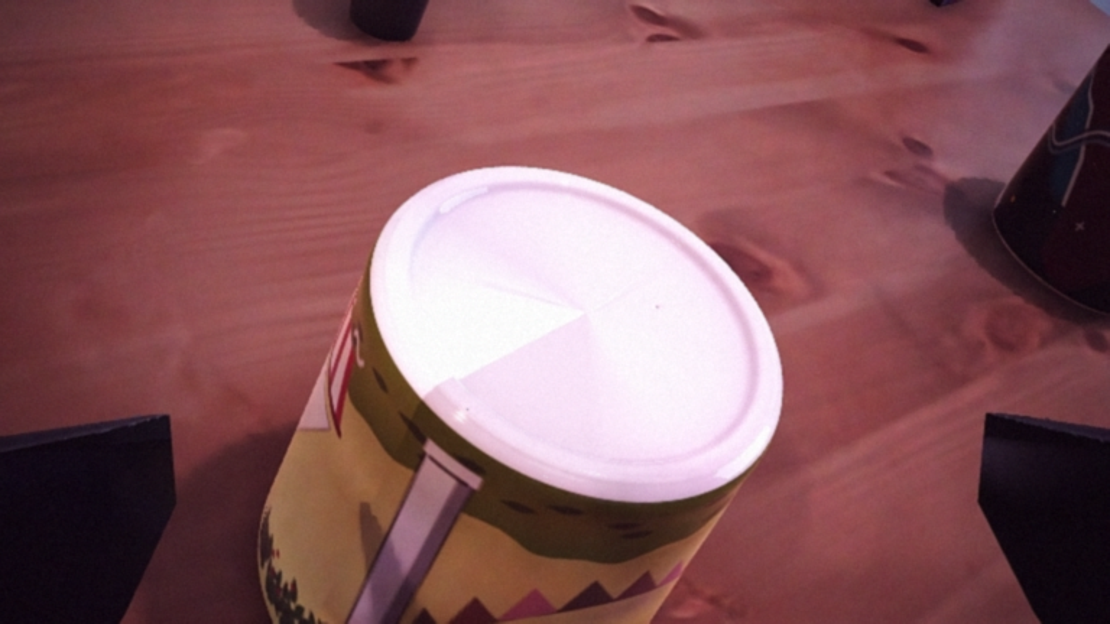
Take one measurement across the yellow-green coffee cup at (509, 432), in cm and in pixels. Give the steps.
Actual size ≈ 6.6 cm
Endpoints: (327, 356), (718, 520)
Size in pixels = √((718 - 327)² + (520 - 356)²) = 424 px
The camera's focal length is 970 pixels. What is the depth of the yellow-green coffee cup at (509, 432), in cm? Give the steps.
Distance from the camera = focal length × actual size / size in pixels = 970 × 6.6 / 424 = 15.1 cm
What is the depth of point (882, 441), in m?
0.281
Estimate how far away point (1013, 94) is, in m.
0.499
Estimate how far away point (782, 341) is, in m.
0.296
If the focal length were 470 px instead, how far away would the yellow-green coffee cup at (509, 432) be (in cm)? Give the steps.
Distance from the camera = focal length × actual size / size in pixels = 470 × 6.6 / 424 = 7.3 cm
